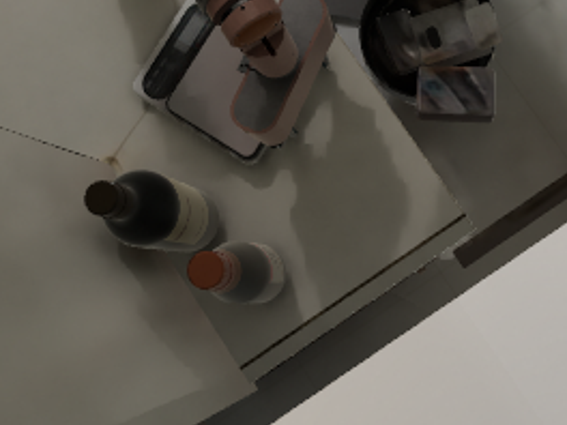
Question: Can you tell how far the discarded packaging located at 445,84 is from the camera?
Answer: 63.2 inches

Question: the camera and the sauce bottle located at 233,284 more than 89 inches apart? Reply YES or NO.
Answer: NO

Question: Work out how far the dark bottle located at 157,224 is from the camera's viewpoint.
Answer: 37.2 inches

